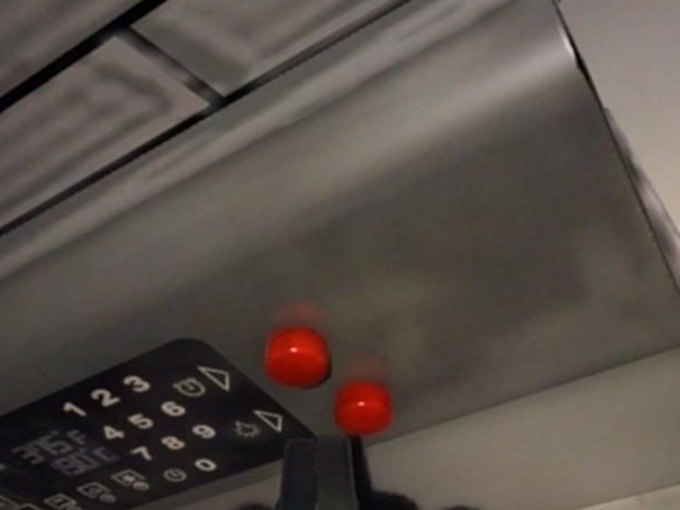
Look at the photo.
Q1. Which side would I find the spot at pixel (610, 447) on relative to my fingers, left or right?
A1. right

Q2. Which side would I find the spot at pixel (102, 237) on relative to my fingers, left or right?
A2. left

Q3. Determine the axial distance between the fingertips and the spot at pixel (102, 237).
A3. Around 0.025 m forward.

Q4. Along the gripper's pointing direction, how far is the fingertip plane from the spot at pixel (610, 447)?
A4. Approximately 0.024 m.

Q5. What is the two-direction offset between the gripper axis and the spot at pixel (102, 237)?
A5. You'd move 0.048 m left and 0.046 m up.

